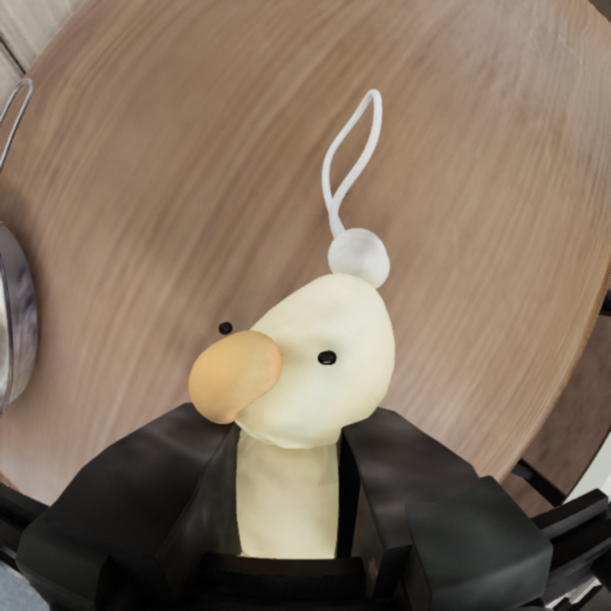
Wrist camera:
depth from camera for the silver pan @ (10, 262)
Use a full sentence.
Along the camera's viewing axis, the silver pan @ (10, 262) is 8.7 centimetres out.
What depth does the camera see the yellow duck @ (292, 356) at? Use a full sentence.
Looking through the camera, the yellow duck @ (292, 356) is about 4.6 centimetres away.
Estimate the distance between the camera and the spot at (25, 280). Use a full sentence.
In this image, the depth of the spot at (25, 280) is roughly 9.5 centimetres.
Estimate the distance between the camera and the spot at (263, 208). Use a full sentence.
Relative to the camera, the spot at (263, 208) sits at a depth of 10.5 centimetres.
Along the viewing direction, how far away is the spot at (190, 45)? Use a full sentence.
The camera sees the spot at (190, 45) at a depth of 9.7 centimetres.
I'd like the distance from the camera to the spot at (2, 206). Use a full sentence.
The distance between the camera and the spot at (2, 206) comes out to 10.1 centimetres.
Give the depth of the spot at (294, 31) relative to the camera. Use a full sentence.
The distance from the camera to the spot at (294, 31) is 9.8 centimetres.
